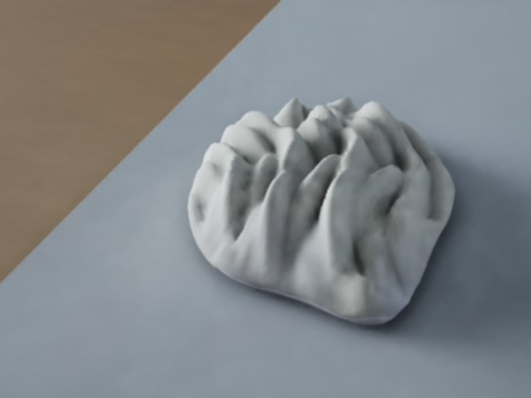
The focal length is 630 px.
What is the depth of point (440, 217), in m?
0.34
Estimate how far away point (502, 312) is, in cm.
30.4
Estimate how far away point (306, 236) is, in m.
0.30
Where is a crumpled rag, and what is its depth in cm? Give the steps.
Position in the image: (382, 208)
Endpoints: (204, 156), (438, 237)
Size in pixels = √((438 − 204)² + (237 − 156)²) = 248 px
True size ≈ 13.3 cm
Distance from the camera = focal length × true size / size in pixels = 630 × 13.3 / 248 = 33.8 cm
